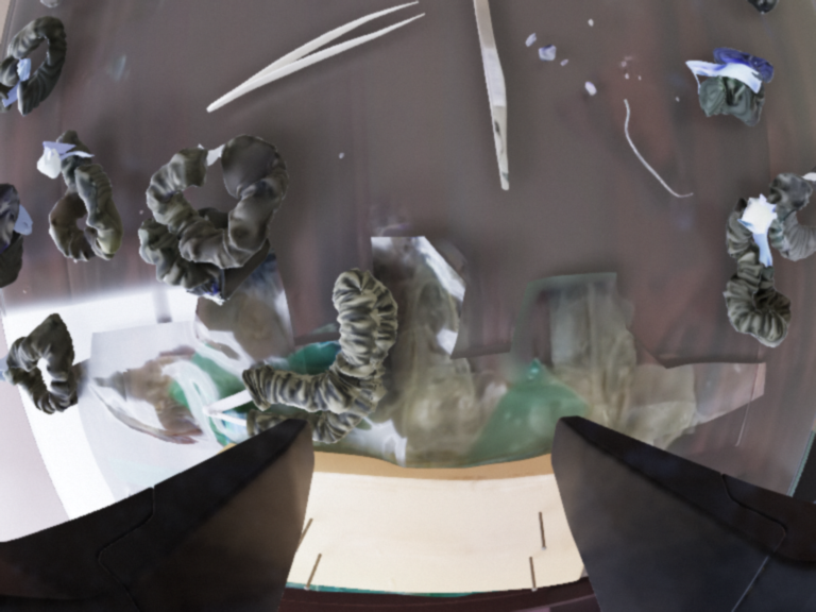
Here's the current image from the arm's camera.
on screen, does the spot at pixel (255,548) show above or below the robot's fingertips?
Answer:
Below
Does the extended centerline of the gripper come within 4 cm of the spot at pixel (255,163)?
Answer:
No
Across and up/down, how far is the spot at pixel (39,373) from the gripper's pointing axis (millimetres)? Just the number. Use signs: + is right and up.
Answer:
(-234, -38)
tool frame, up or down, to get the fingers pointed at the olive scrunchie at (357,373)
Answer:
down
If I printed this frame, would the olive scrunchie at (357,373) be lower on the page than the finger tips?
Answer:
No
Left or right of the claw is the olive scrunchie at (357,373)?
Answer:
left
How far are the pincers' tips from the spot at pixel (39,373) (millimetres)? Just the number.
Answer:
258
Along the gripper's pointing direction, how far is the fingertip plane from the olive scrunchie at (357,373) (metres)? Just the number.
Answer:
0.082
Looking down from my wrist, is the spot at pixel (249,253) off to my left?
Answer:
Yes
